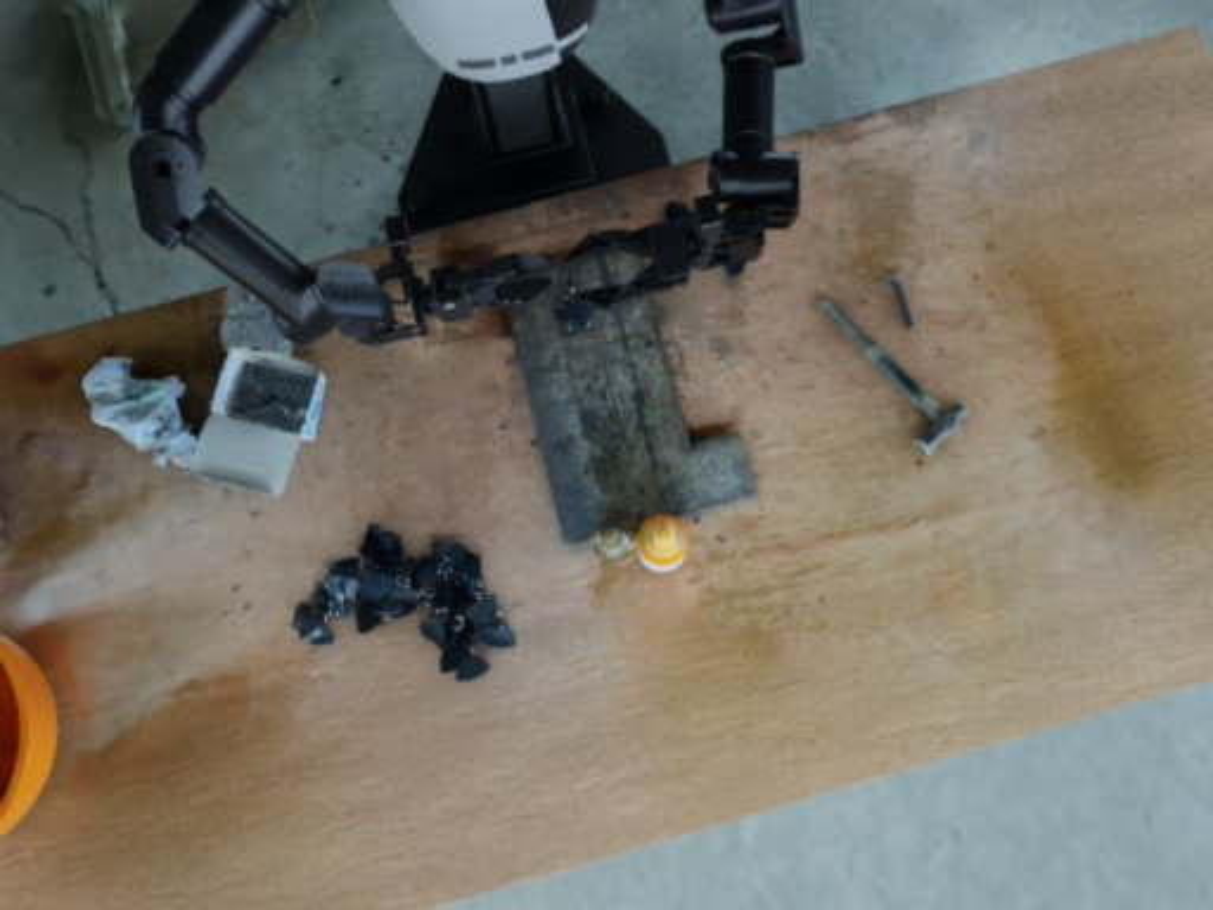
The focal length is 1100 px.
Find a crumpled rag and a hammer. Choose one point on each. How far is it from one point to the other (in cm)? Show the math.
Crumpled rag: at (150, 413), depth: about 166.0 cm
Hammer: at (939, 430), depth: about 165.9 cm
Offset in the image plane: about 118.7 cm
Depth offset = 166.0 - 165.9 = 0.1 cm
Distance = sqrt(offset in the image plane^2 + depth offset^2) = sqrt(118.7^2 + 0.1^2) = 118.7 cm
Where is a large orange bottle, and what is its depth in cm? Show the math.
Position in the image: (669, 534)
Edge pixels: (663, 514), (663, 571)
Span in pixels = 571 - 514 = 57 px
Physical span: about 8.0 cm
Distance from the camera = focal length * physical span / span in pixels = 1100 * 8.0 / 57 = 154.4 cm
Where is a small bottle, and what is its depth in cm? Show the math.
Position in the image: (617, 555)
Edge pixels: (592, 541), (637, 541)
Span in pixels = 637 - 592 = 45 px
Physical span: about 6.3 cm
Distance from the camera = focal length * physical span / span in pixels = 1100 * 6.3 / 45 = 154.0 cm
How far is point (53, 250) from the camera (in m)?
2.625
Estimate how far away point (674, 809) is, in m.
1.580
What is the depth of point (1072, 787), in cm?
232.6
